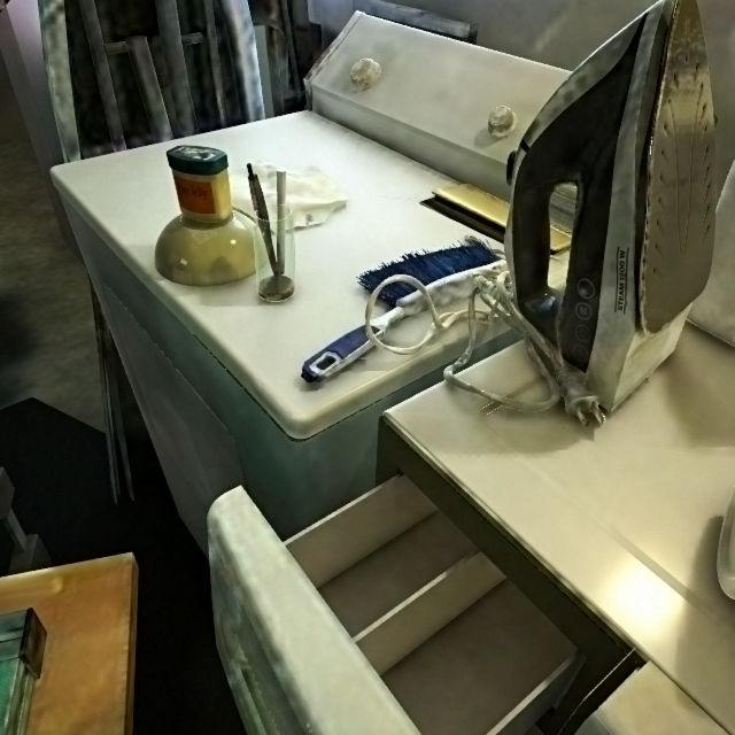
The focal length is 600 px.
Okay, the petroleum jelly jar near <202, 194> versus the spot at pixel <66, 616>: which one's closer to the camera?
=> The spot at pixel <66, 616>.
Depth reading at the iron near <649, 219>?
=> 36.0 cm.
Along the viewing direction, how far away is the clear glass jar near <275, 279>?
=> 65.6 cm.
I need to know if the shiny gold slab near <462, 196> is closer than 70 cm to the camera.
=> No.
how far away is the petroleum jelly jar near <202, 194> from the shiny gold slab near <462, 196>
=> 38.7 cm.
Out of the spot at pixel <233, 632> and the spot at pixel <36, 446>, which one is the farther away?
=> The spot at pixel <36, 446>.
